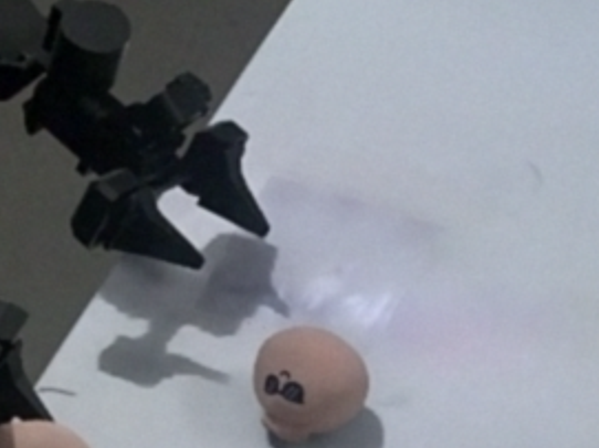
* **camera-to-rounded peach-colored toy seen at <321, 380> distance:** 4.23 metres
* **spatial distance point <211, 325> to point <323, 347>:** 0.17 metres
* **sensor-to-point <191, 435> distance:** 4.28 metres
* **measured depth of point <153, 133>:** 4.30 metres
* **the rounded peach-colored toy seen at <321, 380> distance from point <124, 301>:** 0.24 metres
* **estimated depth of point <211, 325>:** 4.38 metres
